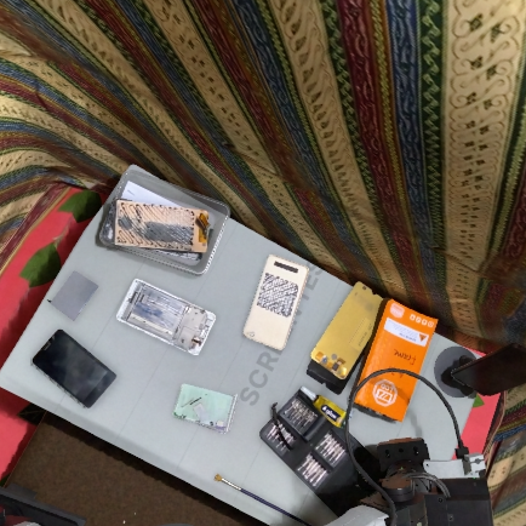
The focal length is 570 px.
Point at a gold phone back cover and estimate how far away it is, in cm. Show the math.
Location: (281, 302)
Endpoints: (261, 344), (289, 260)
Size in pixels = √((289 - 261)² + (344 - 260)²) = 89 px
Physical size ≈ 13.7 cm
Distance from the camera = focal length · physical size / size in pixels = 570 · 13.7 / 89 = 87.7 cm
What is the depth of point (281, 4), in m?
0.349
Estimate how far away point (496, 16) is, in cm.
29.6
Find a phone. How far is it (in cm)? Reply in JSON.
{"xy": [512, 364], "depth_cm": 77.9}
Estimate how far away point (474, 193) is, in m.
0.462
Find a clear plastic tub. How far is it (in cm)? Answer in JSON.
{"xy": [198, 203], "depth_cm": 87.0}
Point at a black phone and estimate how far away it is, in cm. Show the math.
Location: (69, 365)
Endpoints: (45, 344), (103, 392)
Size in pixels = √((103 - 45)² + (392 - 344)²) = 75 px
Physical size ≈ 10.7 cm
Distance from the camera = focal length · physical size / size in pixels = 570 · 10.7 / 75 = 81.3 cm
